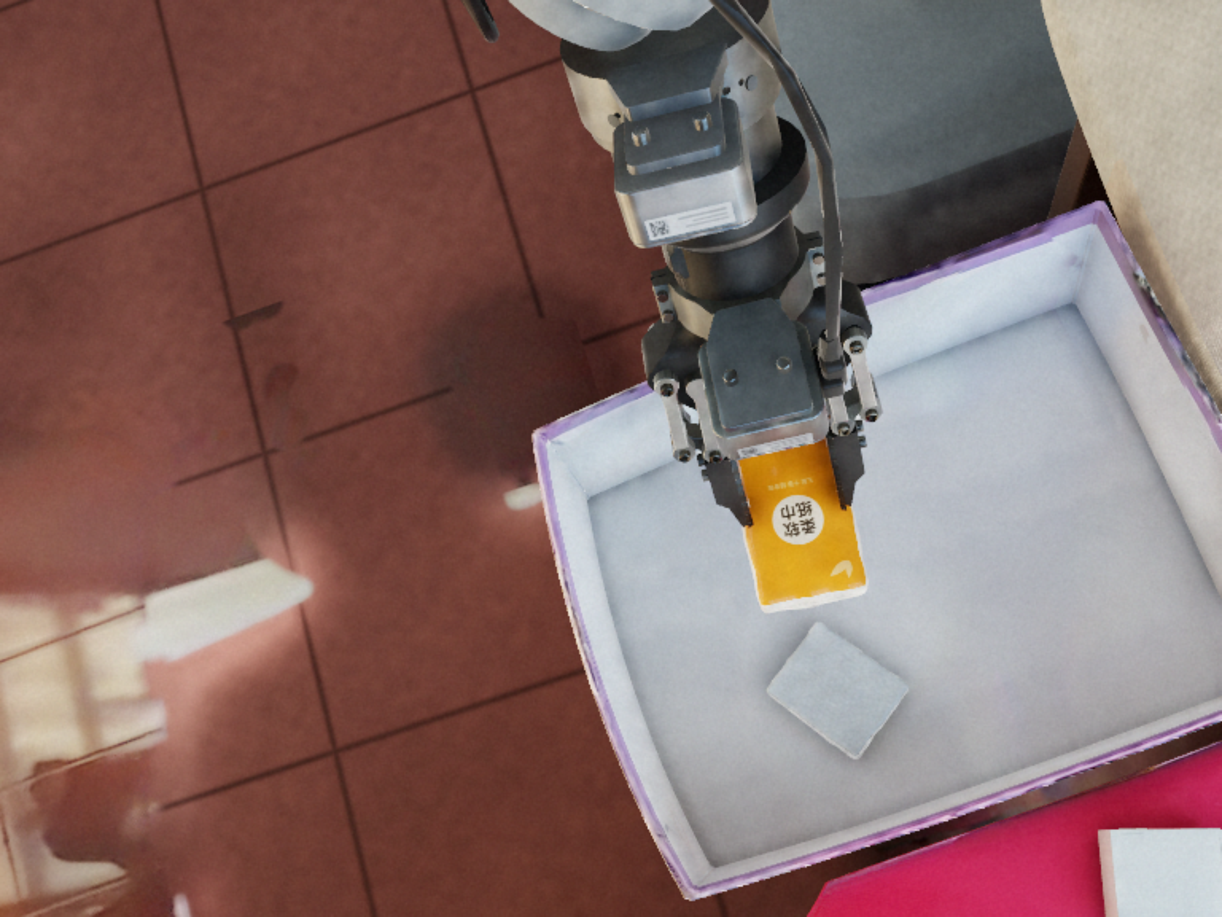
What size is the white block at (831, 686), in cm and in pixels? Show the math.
Actual size ~ 5.9 cm
Edges: (790, 656), (884, 724)
Size in the image = sqrt((884 - 790)**2 + (724 - 656)**2) = 116 px
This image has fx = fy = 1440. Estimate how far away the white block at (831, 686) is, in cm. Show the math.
Depth = focal length * actual size / size in the image = 1440 * 5.9 / 116 = 73.2 cm
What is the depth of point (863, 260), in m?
1.19
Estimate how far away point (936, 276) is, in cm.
71.7
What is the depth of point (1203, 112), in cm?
67.5
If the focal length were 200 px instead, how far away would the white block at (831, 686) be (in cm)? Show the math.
Depth = focal length * actual size / size in the image = 200 * 5.9 / 116 = 10.2 cm
